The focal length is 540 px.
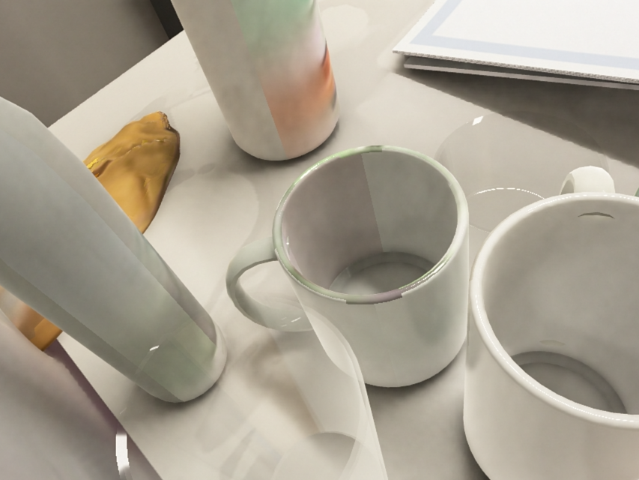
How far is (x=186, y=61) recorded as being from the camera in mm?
467

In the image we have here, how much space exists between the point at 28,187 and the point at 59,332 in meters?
0.193

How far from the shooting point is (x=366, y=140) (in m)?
0.369

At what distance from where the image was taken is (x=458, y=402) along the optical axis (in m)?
0.258

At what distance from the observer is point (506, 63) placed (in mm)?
338

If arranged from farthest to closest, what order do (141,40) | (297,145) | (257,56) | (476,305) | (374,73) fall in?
(141,40), (374,73), (297,145), (257,56), (476,305)

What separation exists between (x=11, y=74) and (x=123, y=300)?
1.420m

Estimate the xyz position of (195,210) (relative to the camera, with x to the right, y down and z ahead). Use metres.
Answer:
(-0.084, -0.020, 0.363)

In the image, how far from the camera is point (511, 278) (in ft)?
0.628

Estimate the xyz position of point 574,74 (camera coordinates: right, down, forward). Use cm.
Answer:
(14.7, -9.5, 31.2)

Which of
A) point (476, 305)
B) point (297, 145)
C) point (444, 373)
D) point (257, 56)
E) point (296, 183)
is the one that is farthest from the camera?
point (297, 145)

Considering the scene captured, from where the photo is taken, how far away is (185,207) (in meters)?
0.367

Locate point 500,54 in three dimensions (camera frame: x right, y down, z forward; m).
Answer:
(0.116, -0.119, 0.347)

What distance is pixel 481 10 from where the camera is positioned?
38.7 cm

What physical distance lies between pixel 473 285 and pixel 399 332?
0.220 ft

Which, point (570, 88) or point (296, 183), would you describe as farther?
point (570, 88)

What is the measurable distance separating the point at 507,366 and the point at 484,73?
268 millimetres

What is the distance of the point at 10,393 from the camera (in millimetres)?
216

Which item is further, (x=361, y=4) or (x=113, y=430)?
(x=361, y=4)

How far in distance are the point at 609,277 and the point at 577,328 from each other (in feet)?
0.144

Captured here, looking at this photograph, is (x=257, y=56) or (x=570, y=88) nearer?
(x=257, y=56)

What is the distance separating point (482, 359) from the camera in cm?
15.3
